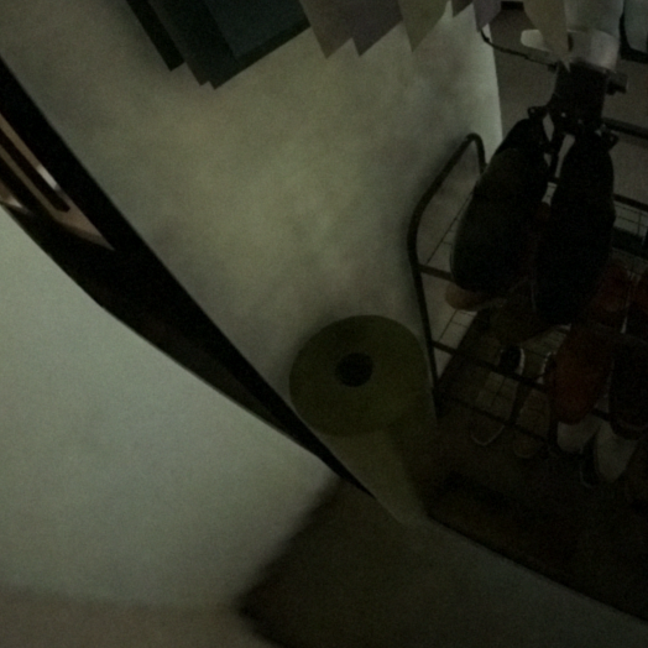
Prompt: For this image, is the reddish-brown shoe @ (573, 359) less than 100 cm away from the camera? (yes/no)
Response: Yes

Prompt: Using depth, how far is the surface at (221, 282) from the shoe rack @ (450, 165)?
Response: 40.3 cm or so.

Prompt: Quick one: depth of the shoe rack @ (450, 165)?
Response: About 54.3 cm from the camera.

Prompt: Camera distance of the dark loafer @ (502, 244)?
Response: Close to 46.7 cm.

